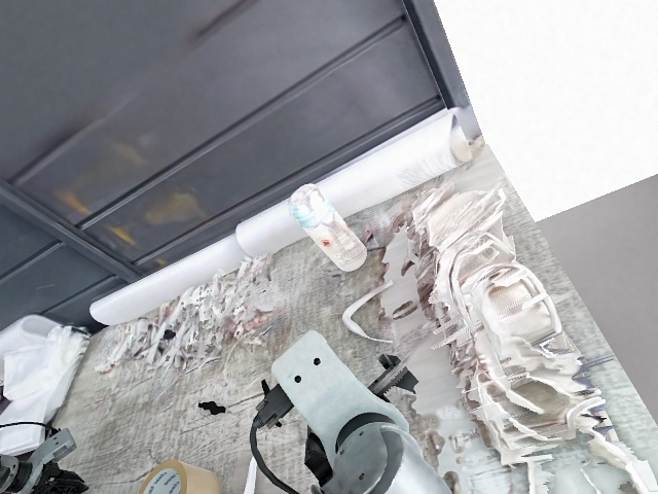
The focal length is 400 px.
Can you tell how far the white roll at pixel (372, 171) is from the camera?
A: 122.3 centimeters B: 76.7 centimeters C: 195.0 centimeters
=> B: 76.7 centimeters
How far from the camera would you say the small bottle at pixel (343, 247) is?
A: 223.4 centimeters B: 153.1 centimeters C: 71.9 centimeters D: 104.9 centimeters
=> C: 71.9 centimeters
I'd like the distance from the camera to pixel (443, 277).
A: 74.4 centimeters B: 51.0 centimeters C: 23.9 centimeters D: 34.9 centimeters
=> B: 51.0 centimeters
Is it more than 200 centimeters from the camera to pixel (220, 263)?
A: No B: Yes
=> A: No
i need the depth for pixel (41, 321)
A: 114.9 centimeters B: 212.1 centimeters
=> A: 114.9 centimeters
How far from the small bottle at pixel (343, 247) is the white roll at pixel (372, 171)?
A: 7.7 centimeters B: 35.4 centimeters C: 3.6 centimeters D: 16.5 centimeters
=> D: 16.5 centimeters
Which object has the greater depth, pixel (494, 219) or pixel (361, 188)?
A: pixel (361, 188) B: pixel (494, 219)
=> A: pixel (361, 188)
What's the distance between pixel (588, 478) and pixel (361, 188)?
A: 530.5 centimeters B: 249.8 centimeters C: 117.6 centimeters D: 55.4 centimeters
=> D: 55.4 centimeters
